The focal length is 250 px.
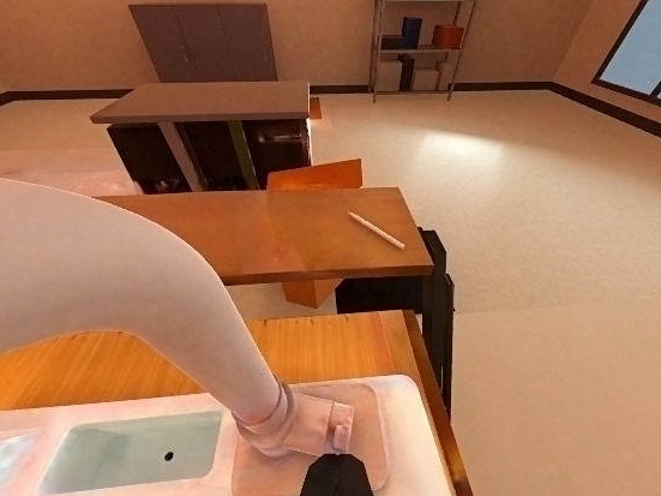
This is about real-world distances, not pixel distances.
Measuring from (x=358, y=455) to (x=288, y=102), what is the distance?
115.8cm

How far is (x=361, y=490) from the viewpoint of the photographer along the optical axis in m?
0.081

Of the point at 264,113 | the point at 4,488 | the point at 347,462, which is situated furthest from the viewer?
the point at 264,113

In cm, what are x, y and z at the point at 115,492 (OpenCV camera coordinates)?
(-11.5, 13.2, 13.4)

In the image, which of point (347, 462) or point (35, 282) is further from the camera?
point (347, 462)

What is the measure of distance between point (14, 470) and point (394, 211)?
1.152ft

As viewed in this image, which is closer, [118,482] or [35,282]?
[35,282]

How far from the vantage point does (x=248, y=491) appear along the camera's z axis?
0.126m

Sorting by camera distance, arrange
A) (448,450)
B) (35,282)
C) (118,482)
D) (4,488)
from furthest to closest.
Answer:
(448,450)
(118,482)
(4,488)
(35,282)

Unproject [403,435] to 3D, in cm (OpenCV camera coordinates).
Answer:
(4.5, 11.4, 14.7)

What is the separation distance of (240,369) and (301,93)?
50.61 inches

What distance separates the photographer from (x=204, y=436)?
18.1cm

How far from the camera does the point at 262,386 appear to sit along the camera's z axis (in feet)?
0.281

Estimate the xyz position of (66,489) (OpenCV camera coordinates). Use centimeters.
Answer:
(-15.7, 14.5, 15.0)

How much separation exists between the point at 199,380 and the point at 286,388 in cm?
7.0

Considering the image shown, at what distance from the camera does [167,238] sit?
0.043 m

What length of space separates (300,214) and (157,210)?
0.178 meters

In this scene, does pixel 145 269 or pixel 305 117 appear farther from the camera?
pixel 305 117

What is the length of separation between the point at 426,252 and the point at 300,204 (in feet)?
0.542

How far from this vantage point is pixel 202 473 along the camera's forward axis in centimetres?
16.6

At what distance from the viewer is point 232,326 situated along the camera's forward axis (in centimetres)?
6.1

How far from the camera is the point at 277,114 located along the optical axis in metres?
0.974

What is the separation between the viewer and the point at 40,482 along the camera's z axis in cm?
13.9
